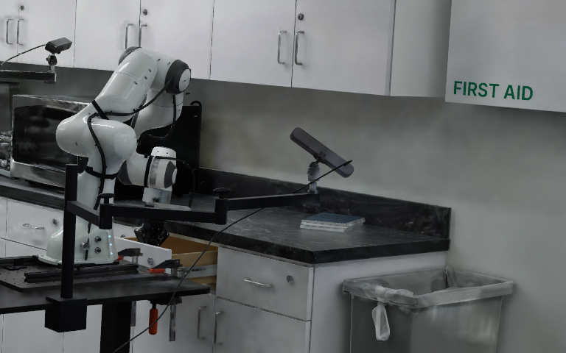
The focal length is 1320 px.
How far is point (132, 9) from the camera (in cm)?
488.7
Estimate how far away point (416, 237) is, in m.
4.228
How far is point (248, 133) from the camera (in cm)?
493.2
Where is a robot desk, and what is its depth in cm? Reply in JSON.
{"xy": [72, 299], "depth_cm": 327.5}
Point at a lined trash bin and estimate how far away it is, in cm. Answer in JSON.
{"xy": [472, 288], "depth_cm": 388.8}
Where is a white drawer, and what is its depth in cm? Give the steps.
Position in the image: (290, 294)
Endpoints: (258, 307), (270, 257)
Size in the image = √((270 - 258)² + (307 - 257)²) = 51 px
Real size ≈ 16.3 cm
Distance = focal length × real size / size in the image = 1320 × 16.3 / 51 = 421.9 cm
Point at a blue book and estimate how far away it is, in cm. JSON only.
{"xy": [336, 220], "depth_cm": 432.8}
